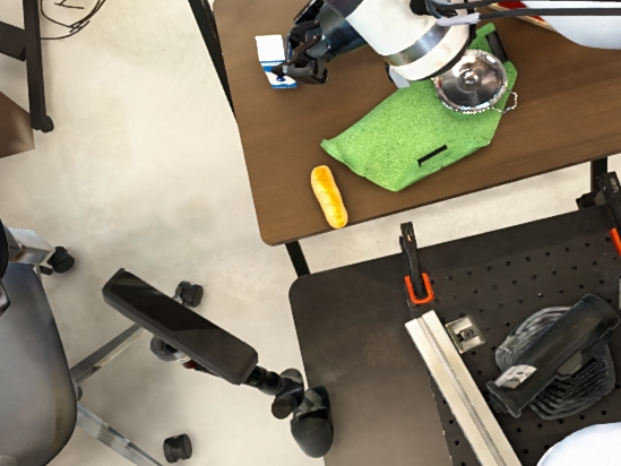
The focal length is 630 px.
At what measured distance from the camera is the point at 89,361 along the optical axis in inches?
59.95

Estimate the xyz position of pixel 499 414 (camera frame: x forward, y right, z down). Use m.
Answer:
(0.793, 0.232, 0.224)

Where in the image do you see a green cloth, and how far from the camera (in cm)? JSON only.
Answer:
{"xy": [415, 143], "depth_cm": 92.9}

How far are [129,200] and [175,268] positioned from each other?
252mm

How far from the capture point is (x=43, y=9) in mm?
2000

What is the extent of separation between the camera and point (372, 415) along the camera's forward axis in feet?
2.718

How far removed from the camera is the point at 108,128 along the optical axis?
1855 mm

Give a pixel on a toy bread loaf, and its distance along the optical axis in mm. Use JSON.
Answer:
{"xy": [327, 197], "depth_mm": 914}

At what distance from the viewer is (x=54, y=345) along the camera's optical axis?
117.0 centimetres

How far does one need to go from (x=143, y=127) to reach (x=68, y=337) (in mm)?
634

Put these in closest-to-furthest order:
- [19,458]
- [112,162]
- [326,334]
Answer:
[326,334] < [19,458] < [112,162]

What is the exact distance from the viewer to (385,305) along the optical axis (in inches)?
33.94

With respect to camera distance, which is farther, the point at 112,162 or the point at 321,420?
the point at 112,162

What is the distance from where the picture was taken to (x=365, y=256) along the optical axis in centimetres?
163.5

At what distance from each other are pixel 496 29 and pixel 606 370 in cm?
49.3

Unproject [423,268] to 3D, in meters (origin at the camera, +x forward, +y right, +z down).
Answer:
(0.867, 0.153, 0.048)

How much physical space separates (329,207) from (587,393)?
40.3 cm

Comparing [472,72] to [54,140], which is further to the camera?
[54,140]

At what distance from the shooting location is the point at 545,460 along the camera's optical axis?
1.387ft
